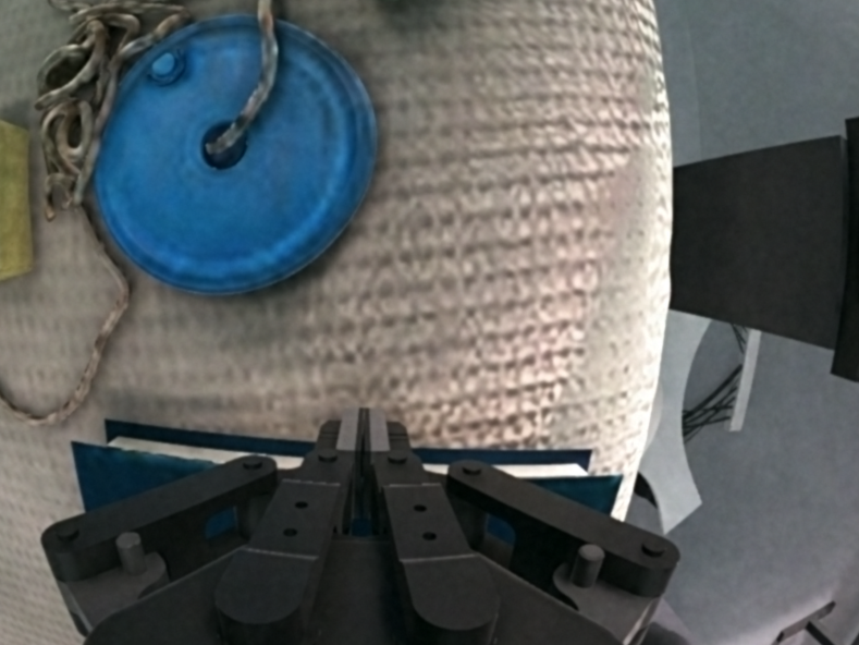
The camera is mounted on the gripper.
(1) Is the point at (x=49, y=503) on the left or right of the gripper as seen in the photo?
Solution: left
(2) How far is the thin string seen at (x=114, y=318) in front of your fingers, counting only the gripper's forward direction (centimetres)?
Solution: 1.6
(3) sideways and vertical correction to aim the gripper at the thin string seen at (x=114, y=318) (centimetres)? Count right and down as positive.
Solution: [-9.7, -4.0]
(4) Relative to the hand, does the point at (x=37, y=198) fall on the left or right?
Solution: left
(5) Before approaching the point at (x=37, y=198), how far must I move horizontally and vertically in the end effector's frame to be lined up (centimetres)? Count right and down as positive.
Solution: [-14.1, -9.2]
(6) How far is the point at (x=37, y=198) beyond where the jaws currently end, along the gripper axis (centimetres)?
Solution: 2.1
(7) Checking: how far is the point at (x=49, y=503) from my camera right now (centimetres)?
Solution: 17.9
